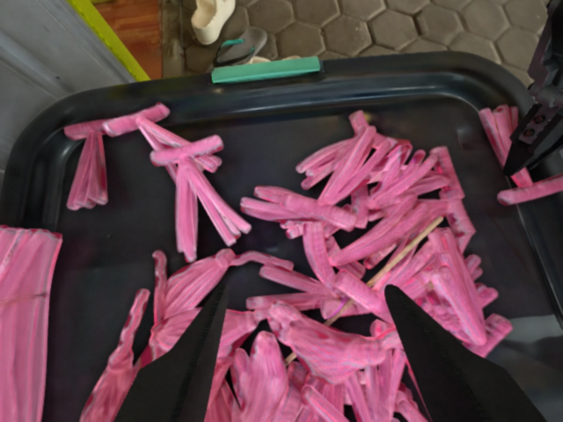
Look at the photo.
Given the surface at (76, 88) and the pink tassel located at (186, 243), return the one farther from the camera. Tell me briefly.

the surface at (76, 88)

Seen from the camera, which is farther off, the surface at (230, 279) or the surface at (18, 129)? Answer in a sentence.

I'd go with the surface at (18, 129).

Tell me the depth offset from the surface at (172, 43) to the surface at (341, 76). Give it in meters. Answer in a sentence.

Depth difference is -0.494 m.

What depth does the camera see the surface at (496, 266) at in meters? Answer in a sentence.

It's about 0.176 m away.

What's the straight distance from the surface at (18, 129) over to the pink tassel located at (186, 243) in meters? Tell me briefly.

Straight line: 0.234 m.

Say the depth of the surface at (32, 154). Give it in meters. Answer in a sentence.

I'd say 0.202 m.

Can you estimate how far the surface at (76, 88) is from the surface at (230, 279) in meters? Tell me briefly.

Close to 0.353 m.

